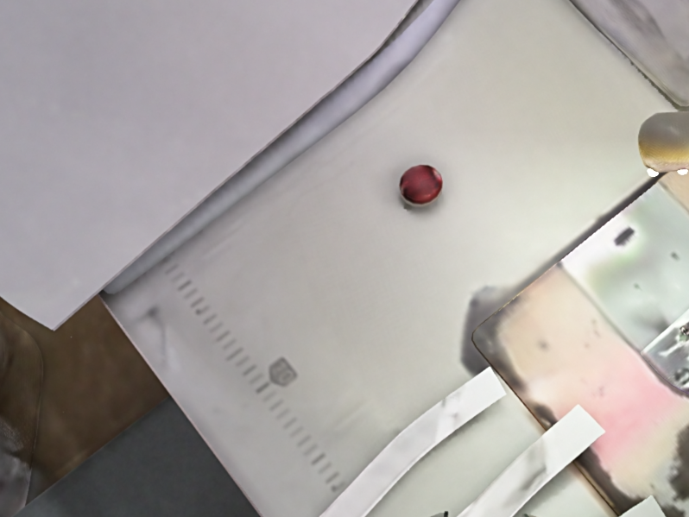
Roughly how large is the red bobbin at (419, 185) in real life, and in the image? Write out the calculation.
Actual span ≈ 2.0 cm
Edge pixels: (398, 185), (442, 185)
Span in the image = 442 - 398 = 44 px
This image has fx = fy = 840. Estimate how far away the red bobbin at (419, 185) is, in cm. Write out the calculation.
Depth = focal length * actual span / span in the image = 840 * 2.0 / 44 = 38.2 cm
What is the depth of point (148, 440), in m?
0.84
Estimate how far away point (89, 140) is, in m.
0.38
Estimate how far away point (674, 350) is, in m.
0.38
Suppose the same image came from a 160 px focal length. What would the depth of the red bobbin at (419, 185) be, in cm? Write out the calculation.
Depth = focal length * actual span / span in the image = 160 * 2.0 / 44 = 7.3 cm
